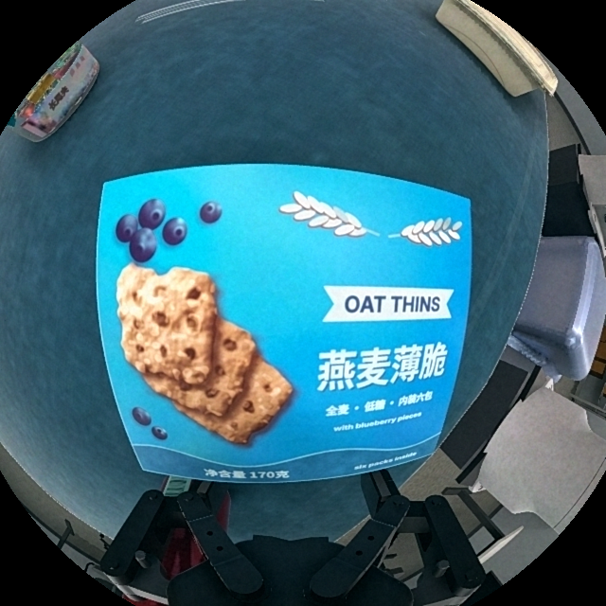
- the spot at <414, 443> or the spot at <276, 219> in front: the spot at <276, 219>
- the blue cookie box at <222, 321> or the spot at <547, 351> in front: the blue cookie box at <222, 321>
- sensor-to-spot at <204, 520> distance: 0.063 m
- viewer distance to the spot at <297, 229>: 0.077 m
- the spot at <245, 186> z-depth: 0.072 m
